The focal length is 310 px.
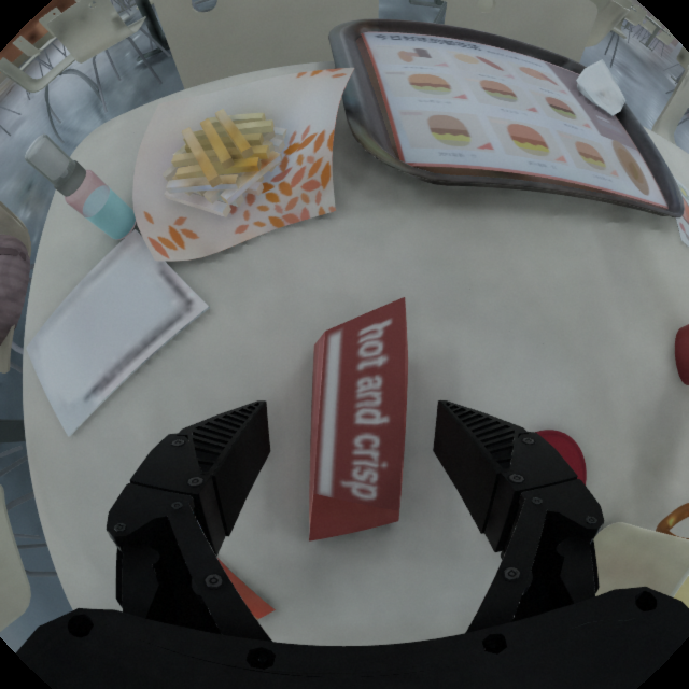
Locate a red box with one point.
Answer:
(377, 342)

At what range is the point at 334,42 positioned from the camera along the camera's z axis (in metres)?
0.214

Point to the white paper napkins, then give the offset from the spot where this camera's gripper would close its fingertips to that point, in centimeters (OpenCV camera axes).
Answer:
(131, 321), offset (-15.4, -5.5, 2.9)

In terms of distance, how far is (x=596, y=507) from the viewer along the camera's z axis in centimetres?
5.3

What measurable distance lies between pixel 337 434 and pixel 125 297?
0.602ft

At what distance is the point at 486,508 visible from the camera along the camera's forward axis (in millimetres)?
82

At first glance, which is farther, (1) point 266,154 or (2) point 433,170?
(2) point 433,170

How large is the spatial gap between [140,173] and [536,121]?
374mm

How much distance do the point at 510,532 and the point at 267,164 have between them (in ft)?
0.753

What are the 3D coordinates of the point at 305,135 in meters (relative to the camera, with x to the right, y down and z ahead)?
(-0.027, -0.145, 0.181)

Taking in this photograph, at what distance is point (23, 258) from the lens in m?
0.506

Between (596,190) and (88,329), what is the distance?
18.27 inches

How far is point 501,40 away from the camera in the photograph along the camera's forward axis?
237mm

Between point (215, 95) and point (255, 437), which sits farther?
point (215, 95)

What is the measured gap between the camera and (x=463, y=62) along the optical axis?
232 mm

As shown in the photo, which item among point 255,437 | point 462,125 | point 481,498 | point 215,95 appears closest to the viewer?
point 481,498

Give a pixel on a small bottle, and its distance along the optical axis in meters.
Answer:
(114,213), 0.172 meters

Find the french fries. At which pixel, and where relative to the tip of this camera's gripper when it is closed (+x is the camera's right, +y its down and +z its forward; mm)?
(214, 182), offset (-85, -139, 10)

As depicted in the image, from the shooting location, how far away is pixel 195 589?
3.8cm

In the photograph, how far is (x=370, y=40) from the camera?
0.783 ft

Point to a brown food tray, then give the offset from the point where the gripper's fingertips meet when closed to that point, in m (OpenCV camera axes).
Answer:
(445, 136), offset (0.079, -0.210, 0.052)

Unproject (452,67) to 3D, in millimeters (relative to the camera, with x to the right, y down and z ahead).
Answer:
(118, -302, 229)
